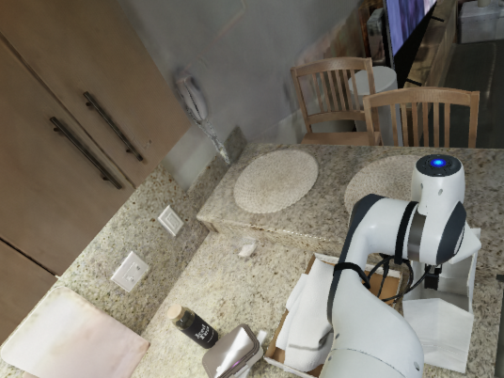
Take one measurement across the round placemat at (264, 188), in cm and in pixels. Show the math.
Real size ≈ 39.4 cm
Edges: (237, 205), (314, 157)
Size in the image = √((314 − 237)² + (205 − 157)²) = 91 px
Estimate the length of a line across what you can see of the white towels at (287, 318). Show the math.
Real size ≈ 25.4 cm
Edges: (279, 347), (302, 273)
Size in the image = √((302 − 279)² + (347 − 273)²) = 77 px
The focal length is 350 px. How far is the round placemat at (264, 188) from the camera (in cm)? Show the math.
Depth = focal length × real size / size in the image = 350 × 39.4 / 91 = 151.5 cm
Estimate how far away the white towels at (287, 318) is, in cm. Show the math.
Depth = focal length × real size / size in the image = 350 × 25.4 / 77 = 115.5 cm
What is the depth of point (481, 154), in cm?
124.8
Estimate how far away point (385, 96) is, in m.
1.525
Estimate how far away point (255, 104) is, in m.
1.818
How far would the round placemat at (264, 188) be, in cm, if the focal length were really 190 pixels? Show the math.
Depth = focal length × real size / size in the image = 190 × 39.4 / 91 = 82.3 cm
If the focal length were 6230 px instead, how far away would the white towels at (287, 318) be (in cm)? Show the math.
Depth = focal length × real size / size in the image = 6230 × 25.4 / 77 = 2055.1 cm
